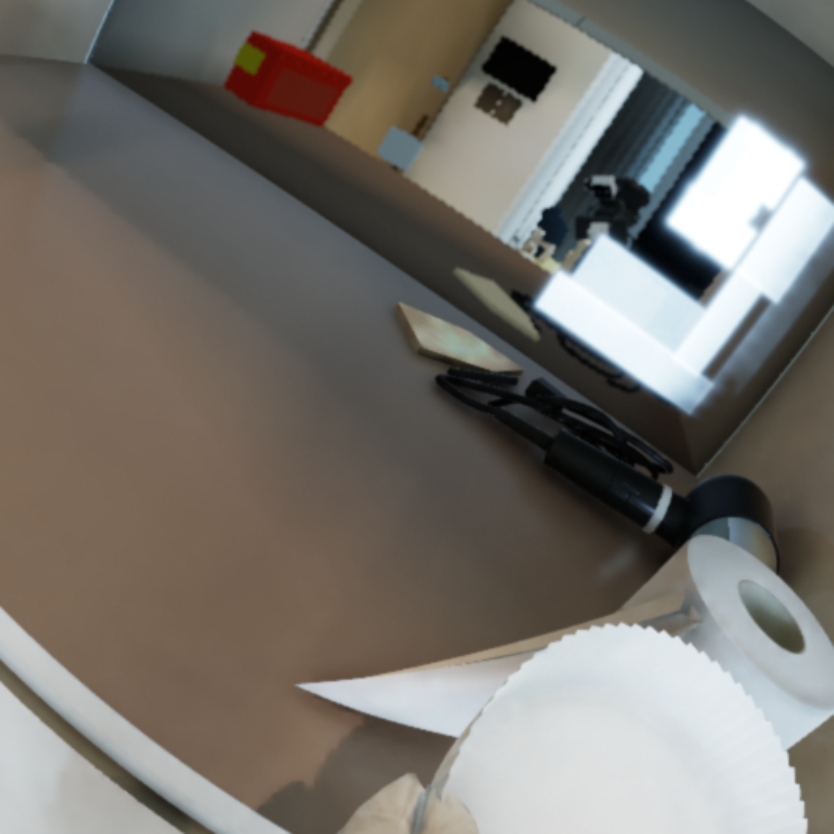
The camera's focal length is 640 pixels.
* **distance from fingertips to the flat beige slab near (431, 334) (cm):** 44.7
